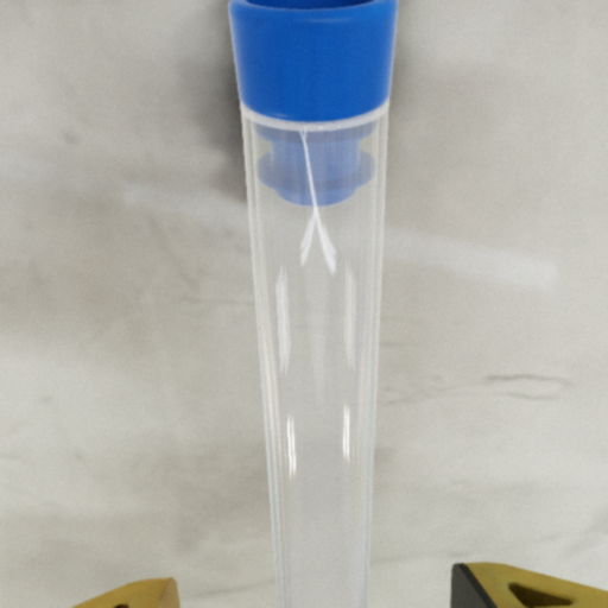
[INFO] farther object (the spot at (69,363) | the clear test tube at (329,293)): the spot at (69,363)
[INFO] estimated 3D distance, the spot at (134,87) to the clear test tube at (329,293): 1.2 in
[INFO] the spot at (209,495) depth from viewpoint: 4.6 in
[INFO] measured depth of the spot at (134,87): 3.1 in
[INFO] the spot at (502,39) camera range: 3.1 in
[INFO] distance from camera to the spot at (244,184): 3.4 in
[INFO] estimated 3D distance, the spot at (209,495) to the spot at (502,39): 3.1 in
